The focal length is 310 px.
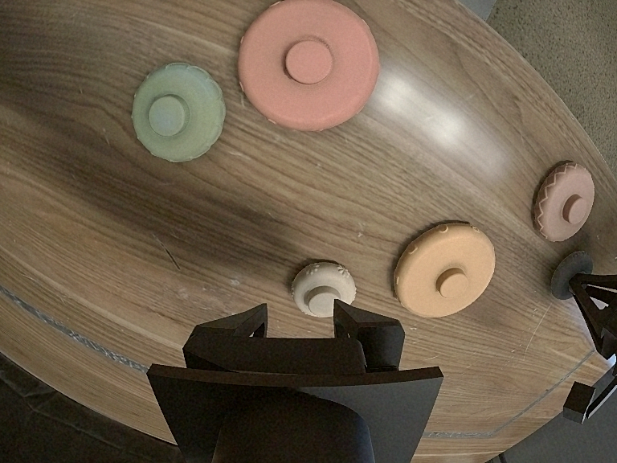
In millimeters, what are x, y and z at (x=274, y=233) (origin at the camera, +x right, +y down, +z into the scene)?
(-26, 2, 230)

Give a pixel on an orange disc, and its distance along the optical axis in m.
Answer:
(421, 274), 0.228 m

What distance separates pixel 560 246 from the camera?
0.240 metres

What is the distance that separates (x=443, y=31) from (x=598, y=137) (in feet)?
5.261

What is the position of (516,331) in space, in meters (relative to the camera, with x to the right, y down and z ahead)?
(0.251, 0.121, 0.297)

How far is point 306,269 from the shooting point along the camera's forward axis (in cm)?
23.5

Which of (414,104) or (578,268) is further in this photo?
(578,268)

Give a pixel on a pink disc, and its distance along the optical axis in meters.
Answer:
[565,196], 0.195 meters

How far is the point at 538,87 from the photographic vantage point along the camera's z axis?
0.170 meters

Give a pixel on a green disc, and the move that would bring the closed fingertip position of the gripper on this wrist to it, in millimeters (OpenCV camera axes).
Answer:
(177, 93), offset (-75, -136, -32)

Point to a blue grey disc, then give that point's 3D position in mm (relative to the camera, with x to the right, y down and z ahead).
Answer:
[564, 272], at (262, 42, 235)

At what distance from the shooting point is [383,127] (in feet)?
0.631

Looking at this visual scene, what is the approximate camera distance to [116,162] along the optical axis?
0.656 ft

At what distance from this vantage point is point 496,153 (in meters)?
0.198

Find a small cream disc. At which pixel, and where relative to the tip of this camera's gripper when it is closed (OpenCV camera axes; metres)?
[318,288], offset (0.013, -0.008, 0.035)

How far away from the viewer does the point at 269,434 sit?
0.074 m

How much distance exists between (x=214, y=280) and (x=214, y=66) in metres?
0.170

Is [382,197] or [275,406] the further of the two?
[382,197]

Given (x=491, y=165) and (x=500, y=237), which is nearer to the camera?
(x=491, y=165)

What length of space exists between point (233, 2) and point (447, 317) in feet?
1.054

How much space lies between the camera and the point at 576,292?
218mm

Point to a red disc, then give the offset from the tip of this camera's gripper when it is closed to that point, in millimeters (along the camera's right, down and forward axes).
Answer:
[320,87], offset (12, -135, -31)

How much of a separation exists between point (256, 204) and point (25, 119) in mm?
231
